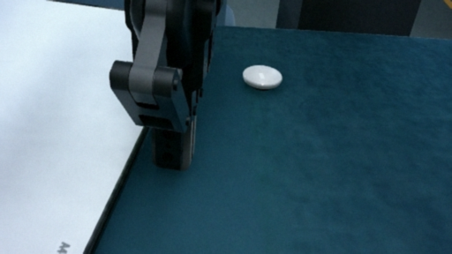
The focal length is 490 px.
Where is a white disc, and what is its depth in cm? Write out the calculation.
Position in the image: (252, 78)
Edges: (243, 78), (282, 78)
Size in the image = 282 - 243 = 39 px
Real size ~ 2.9 cm
Depth = focal length * real size / size in the image = 490 * 2.9 / 39 = 36.4 cm
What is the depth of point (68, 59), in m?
0.365
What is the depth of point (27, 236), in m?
0.229
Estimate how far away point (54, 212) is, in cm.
24.2
